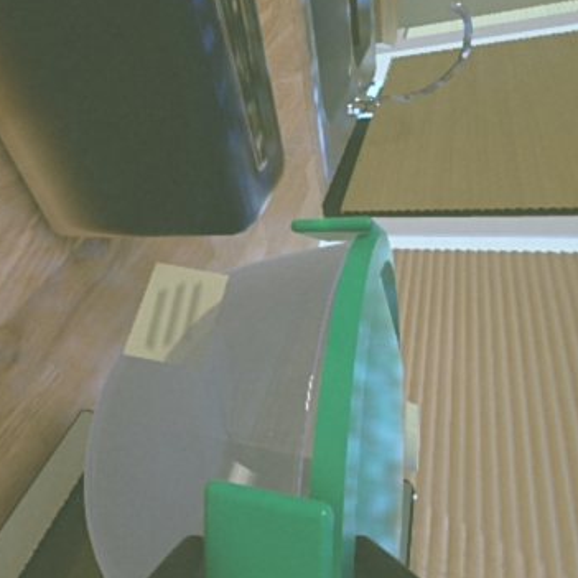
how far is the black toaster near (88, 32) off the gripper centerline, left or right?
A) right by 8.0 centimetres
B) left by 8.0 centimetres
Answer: B) left by 8.0 centimetres
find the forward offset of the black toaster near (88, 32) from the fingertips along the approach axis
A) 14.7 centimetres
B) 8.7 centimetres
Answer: A) 14.7 centimetres
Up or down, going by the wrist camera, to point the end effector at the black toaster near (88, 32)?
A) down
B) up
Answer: B) up
